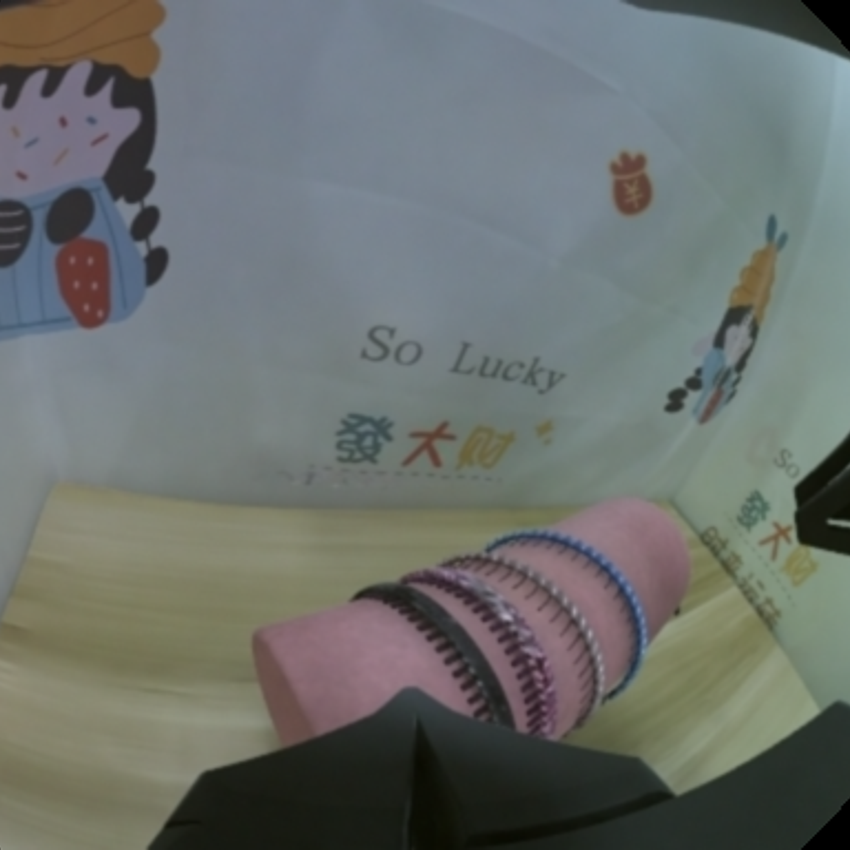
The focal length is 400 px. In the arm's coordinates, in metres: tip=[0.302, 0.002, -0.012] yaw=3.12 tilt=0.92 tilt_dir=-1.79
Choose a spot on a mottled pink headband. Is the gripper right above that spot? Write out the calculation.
Mottled pink headband: at (545, 713)
Where the gripper would land: (387, 730)
Error right in the image ≈ 0.064 m
Error up in the image ≈ 0.009 m
Image right, in the arm's axes = (cos(yaw), sin(yaw)) = (cos(3.12), sin(3.12)) = (-1.000, 0.022)
Image up, in the arm's axes = (-sin(yaw), cos(yaw)) = (-0.022, -1.000)
Move = error right × image right + error up × image up = 0.064 × (-1.000, 0.022) + 0.009 × (-0.022, -1.000) = (-0.064, -0.008) m
Goal = tip + move = (0.302, 0.002) + (-0.064, -0.008) = (0.238, -0.006) m
Distance to move = √((-0.064)² + (-0.008)²) = 0.064 m
Lined up (within 0.02 m)? 0.064 ≥ 0.02, so no
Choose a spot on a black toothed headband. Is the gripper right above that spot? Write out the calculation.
Black toothed headband: at (443, 620)
Where the gripper would land: (387, 730)
Error right in the image ≈ 0.019 m
Error up in the image ≈ 0.042 m
Image right, in the arm's axes = (cos(yaw), sin(yaw)) = (cos(3.12), sin(3.12)) = (-1.000, 0.022)
Image up, in the arm's axes = (-sin(yaw), cos(yaw)) = (-0.022, -1.000)
Move = error right × image right + error up × image up = 0.019 × (-1.000, 0.022) + 0.042 × (-0.022, -1.000) = (-0.020, -0.042) m
Goal = tip + move = (0.302, 0.002) + (-0.020, -0.042) = (0.282, -0.040) m
Distance to move = √((-0.020)² + (-0.042)²) = 0.047 m
Lined up (within 0.02 m)? 0.047 ≥ 0.02, so no
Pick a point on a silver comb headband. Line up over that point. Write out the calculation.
Silver comb headband: at (563, 600)
Where the gripper would land: (387, 730)
Error right in the image ≈ 0.076 m
Error up in the image ≈ 0.057 m
Image right, in the arm's axes = (cos(yaw), sin(yaw)) = (cos(3.12), sin(3.12)) = (-1.000, 0.022)
Image up, in the arm's axes = (-sin(yaw), cos(yaw)) = (-0.022, -1.000)
Move = error right × image right + error up × image up = 0.076 × (-1.000, 0.022) + 0.057 × (-0.022, -1.000) = (-0.077, -0.055) m
Goal = tip + move = (0.302, 0.002) + (-0.077, -0.055) = (0.225, -0.053) m
Distance to move = √((-0.077)² + (-0.055)²) = 0.095 m
Already lined up (within 0.02 m)? 0.095 ≥ 0.02, so no
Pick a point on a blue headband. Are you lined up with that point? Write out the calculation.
Blue headband: at (640, 643)
Where the gripper would land: (387, 730)
Error right in the image ≈ 0.138 m
Error up in the image ≈ 0.045 m
Image right, in the arm's axes = (cos(yaw), sin(yaw)) = (cos(3.12), sin(3.12)) = (-1.000, 0.022)
Image up, in the arm's axes = (-sin(yaw), cos(yaw)) = (-0.022, -1.000)
Move = error right × image right + error up × image up = 0.138 × (-1.000, 0.022) + 0.045 × (-0.022, -1.000) = (-0.139, -0.042) m
Goal = tip + move = (0.302, 0.002) + (-0.139, -0.042) = (0.163, -0.040) m
Distance to move = √((-0.139)² + (-0.042)²) = 0.145 m
Lined up (within 0.02 m)? 0.145 ≥ 0.02, so no
